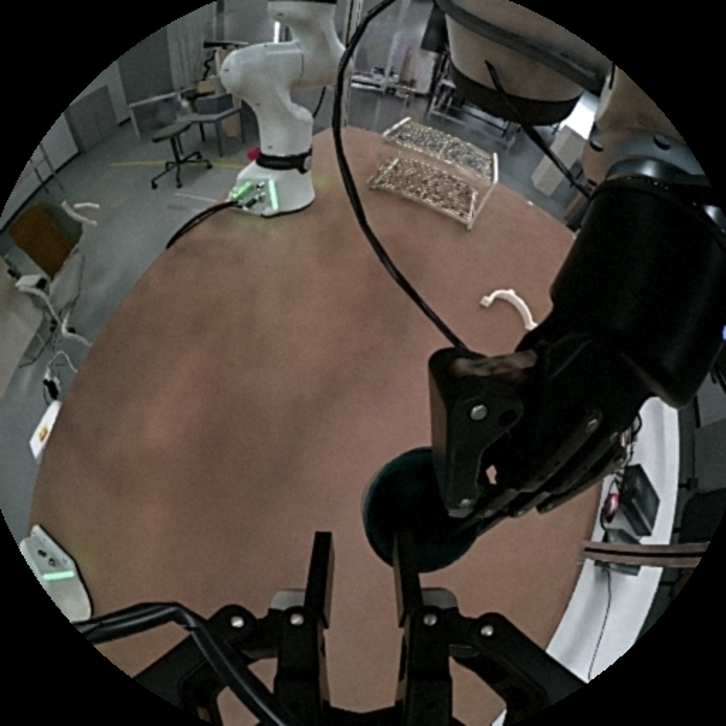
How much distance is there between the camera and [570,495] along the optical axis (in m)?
0.097

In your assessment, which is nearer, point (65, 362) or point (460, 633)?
point (460, 633)

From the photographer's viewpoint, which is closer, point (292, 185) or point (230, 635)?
point (230, 635)

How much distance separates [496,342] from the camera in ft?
1.657

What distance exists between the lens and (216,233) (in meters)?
0.501

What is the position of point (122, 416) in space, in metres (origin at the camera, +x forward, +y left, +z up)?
(0.330, 0.418, -0.092)

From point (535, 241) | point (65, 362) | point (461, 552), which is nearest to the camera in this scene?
point (461, 552)

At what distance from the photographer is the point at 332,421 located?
39.7 cm

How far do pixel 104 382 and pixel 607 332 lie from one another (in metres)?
0.628

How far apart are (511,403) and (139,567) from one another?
0.553 metres

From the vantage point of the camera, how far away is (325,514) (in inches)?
13.51

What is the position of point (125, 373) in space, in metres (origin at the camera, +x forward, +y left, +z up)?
(0.357, 0.434, -0.019)

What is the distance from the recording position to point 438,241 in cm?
59.3

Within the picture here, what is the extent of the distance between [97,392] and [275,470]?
39.1 centimetres

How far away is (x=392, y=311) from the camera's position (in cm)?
48.9

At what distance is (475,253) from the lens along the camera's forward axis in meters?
0.604

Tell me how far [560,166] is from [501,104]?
6.3cm
